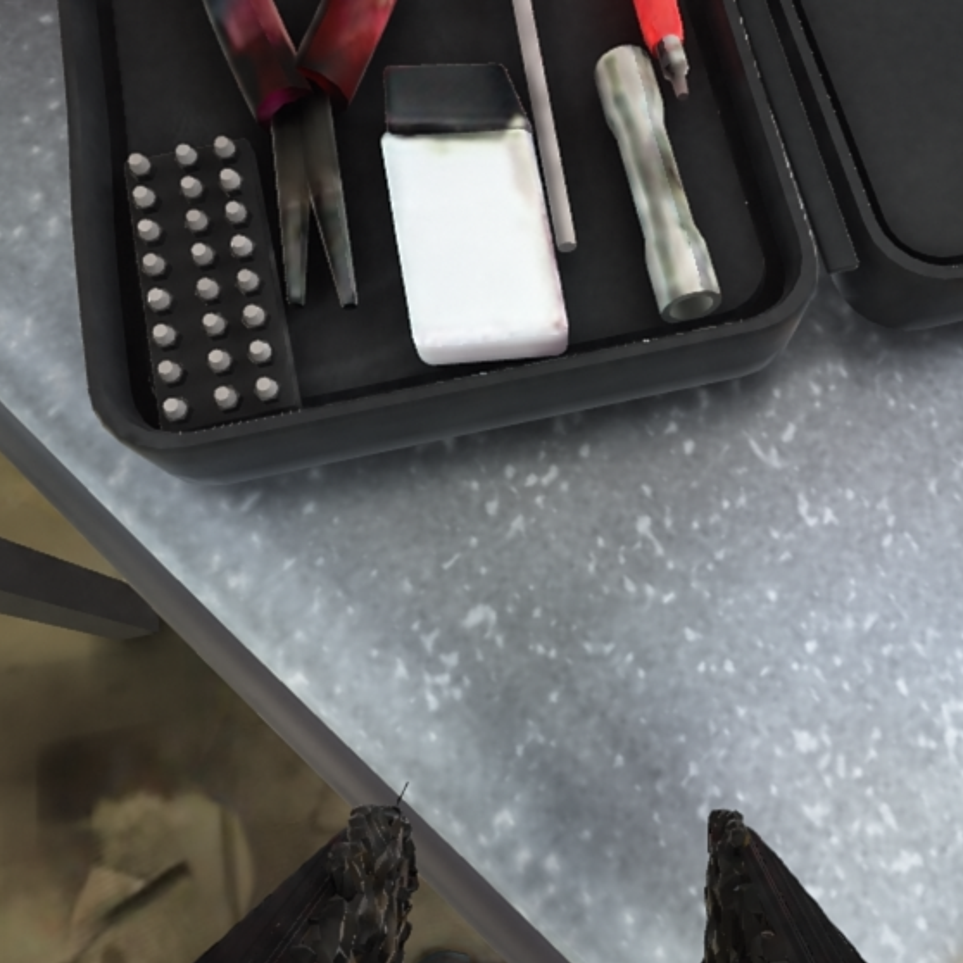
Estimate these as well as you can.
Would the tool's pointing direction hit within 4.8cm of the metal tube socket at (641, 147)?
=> No
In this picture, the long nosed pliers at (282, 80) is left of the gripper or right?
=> Left
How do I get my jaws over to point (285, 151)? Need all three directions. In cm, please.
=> 7.4cm to the left, 6.5cm up, 16.2cm forward
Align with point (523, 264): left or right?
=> Left
